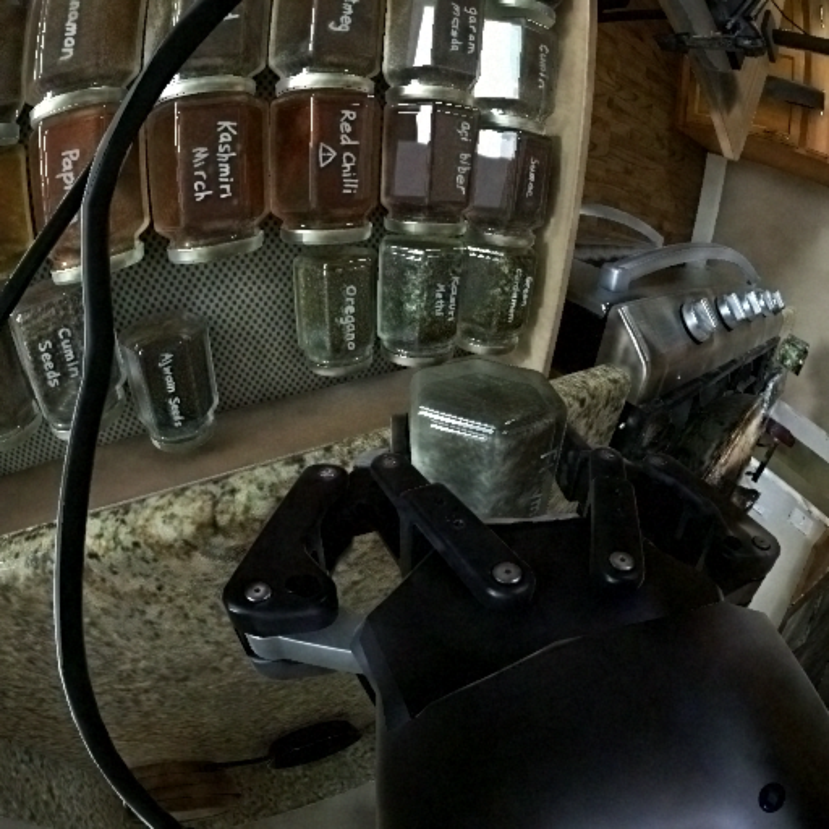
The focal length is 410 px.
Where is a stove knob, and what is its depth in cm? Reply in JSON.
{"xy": [703, 316], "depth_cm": 36.4}
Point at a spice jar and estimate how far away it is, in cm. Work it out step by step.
Position in the image: (326, 321)
Opposite edges: (294, 305), (377, 305)
Size in pixels = 377 - 294 = 83 px
Real size ≈ 6.0 cm
Depth = focal length · real size / size in pixels = 410 · 6.0 / 83 = 29.6 cm
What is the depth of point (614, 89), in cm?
114.3
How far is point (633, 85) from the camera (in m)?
1.164
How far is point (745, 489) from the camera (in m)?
0.397
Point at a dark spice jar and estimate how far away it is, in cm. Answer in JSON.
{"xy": [434, 178], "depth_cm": 24.1}
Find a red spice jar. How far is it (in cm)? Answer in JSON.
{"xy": [203, 182], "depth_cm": 17.4}
